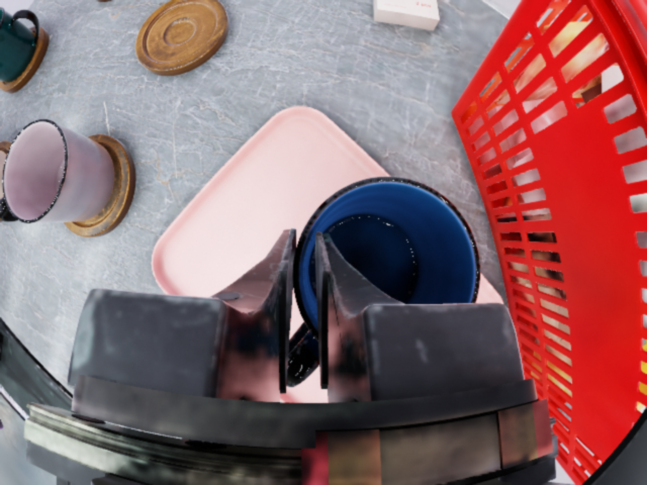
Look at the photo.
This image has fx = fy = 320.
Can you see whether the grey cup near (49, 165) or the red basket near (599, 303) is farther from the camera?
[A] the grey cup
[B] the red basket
[A]
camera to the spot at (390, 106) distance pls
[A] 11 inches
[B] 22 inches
[A]
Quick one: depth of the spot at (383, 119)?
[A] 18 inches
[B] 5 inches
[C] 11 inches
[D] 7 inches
[C]
